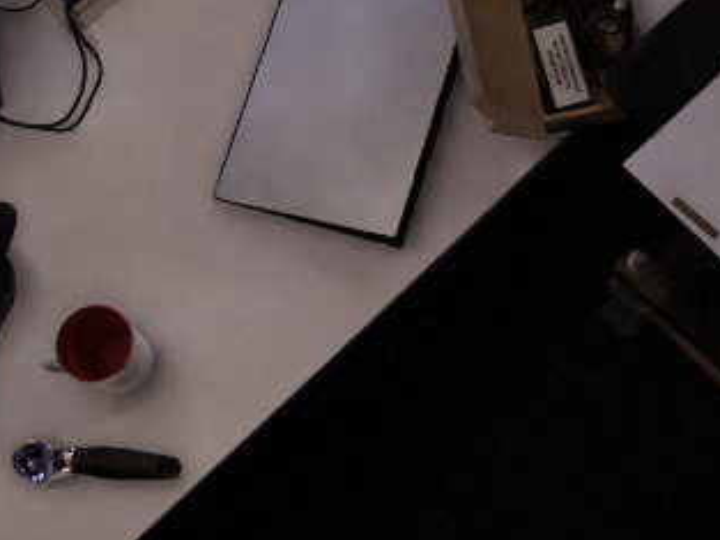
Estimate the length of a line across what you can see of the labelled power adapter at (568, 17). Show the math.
Actual size ≈ 11.6 cm
Endpoints: (529, 26), (630, 5)
Size in pixels = √((630 − 529)² + (26 − 5)²) = 103 px
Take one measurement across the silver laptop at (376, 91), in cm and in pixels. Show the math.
Actual size ≈ 22.6 cm
Endpoints: (260, 56), (443, 112)
Size in pixels = √((443 − 260)² + (112 − 56)²) = 191 px
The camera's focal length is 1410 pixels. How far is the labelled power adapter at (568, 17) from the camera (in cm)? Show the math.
Depth = focal length × actual size / size in pixels = 1410 × 11.6 / 103 = 158.8 cm
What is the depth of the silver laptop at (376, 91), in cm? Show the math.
Depth = focal length × actual size / size in pixels = 1410 × 22.6 / 191 = 166.8 cm
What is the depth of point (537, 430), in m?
2.258
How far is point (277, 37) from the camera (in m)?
1.655
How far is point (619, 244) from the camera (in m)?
2.331
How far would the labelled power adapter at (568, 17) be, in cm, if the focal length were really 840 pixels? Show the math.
Depth = focal length × actual size / size in pixels = 840 × 11.6 / 103 = 94.6 cm
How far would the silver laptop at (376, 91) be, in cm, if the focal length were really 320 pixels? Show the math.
Depth = focal length × actual size / size in pixels = 320 × 22.6 / 191 = 37.9 cm
